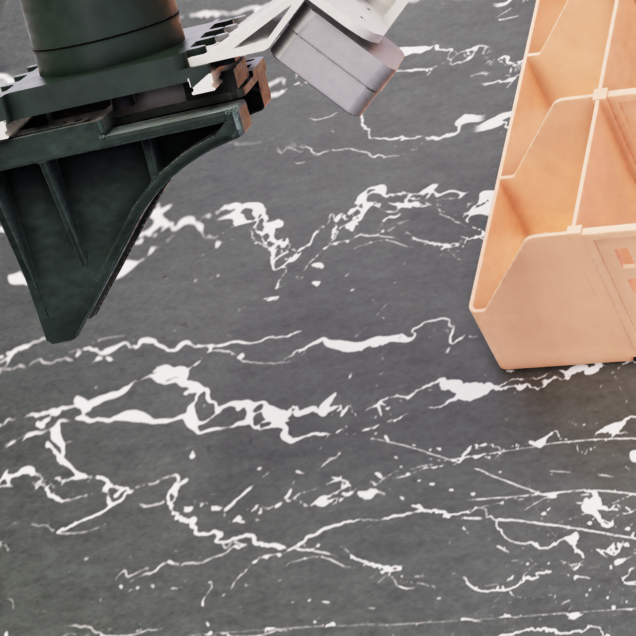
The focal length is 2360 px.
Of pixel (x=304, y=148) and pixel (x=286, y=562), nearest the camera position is pixel (x=286, y=562).
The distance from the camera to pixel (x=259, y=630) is 1054 millimeters.
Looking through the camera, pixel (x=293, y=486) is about 1100 millimeters away.
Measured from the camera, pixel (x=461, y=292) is 1138 millimeters away.
